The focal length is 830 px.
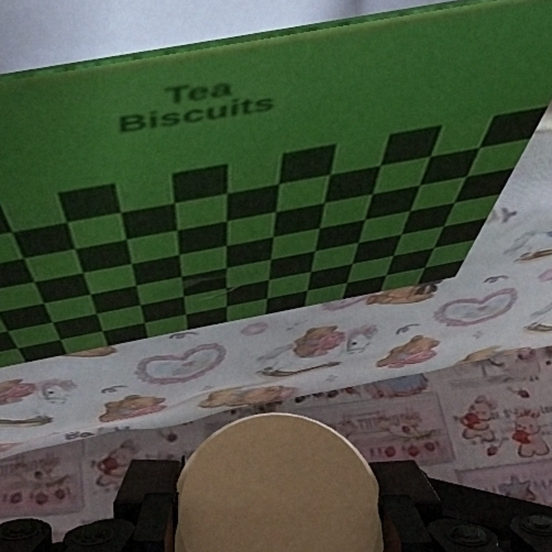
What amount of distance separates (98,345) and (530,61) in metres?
0.16

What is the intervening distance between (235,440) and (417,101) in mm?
104

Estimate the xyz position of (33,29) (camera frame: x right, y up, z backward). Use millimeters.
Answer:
(-90, 92, -304)

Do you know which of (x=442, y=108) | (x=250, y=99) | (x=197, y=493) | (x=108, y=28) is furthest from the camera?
(x=108, y=28)

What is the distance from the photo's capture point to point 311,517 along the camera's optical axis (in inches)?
4.62

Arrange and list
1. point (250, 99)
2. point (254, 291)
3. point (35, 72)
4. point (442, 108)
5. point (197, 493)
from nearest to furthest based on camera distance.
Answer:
point (197, 493) → point (35, 72) → point (250, 99) → point (442, 108) → point (254, 291)

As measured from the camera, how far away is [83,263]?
0.22 m

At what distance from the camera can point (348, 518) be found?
0.385ft

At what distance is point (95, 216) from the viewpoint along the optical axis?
20.3 centimetres

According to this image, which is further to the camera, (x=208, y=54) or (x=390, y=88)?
(x=390, y=88)

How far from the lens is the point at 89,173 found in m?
0.19

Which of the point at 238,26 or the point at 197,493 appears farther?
the point at 238,26

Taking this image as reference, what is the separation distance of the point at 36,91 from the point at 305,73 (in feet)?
0.18

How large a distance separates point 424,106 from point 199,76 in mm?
59

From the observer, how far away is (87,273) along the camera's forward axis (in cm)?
22.7

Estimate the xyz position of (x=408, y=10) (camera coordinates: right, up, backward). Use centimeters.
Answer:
(2.7, 5.4, -16.8)

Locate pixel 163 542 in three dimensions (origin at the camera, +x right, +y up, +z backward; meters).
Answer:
(-0.014, -0.033, -0.104)

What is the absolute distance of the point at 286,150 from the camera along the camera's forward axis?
0.20 meters

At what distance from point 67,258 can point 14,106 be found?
0.06 meters

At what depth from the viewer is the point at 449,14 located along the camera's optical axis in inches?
6.69

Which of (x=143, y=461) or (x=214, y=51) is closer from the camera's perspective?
(x=143, y=461)

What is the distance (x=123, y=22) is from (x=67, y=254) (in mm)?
133

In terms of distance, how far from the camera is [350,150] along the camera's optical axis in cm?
20.5
